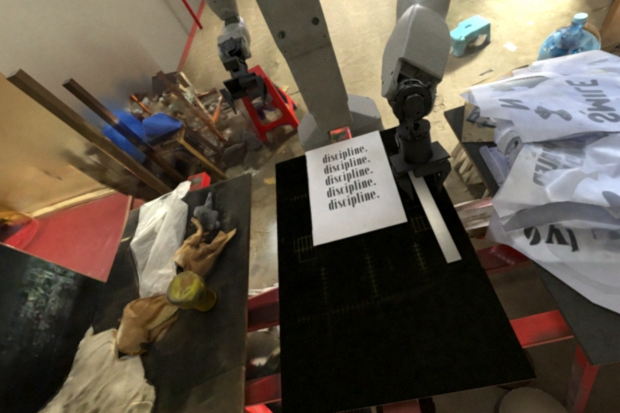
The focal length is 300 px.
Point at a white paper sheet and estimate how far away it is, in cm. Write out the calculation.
Location: (345, 204)
Endpoints: (309, 198), (392, 175)
Size in the image = sqrt((392 - 309)^2 + (198 - 175)^2) = 86 px
Physical size: about 21.1 cm
Depth = focal length * physical size / size in the image = 300 * 21.1 / 86 = 73.6 cm
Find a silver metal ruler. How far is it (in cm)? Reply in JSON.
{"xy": [437, 220], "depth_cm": 60.8}
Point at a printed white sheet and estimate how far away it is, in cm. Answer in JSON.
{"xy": [532, 96], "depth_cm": 63.7}
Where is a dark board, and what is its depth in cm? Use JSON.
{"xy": [587, 323], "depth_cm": 45.0}
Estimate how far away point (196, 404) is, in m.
0.540
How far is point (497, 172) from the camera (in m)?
0.616
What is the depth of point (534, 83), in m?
0.682
